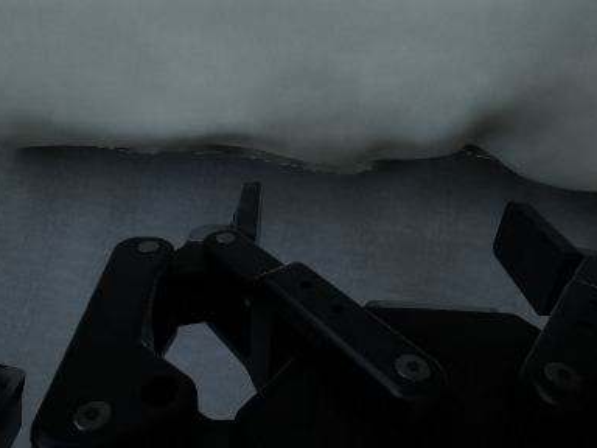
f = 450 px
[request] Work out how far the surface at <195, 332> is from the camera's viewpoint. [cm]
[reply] 23.0 centimetres
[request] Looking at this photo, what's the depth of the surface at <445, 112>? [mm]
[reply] 172 millimetres
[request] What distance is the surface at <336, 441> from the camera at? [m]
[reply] 0.069 metres
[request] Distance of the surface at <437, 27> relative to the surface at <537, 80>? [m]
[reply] 0.042 metres
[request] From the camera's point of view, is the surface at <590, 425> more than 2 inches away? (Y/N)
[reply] Y
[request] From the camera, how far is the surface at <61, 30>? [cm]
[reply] 16.1 centimetres
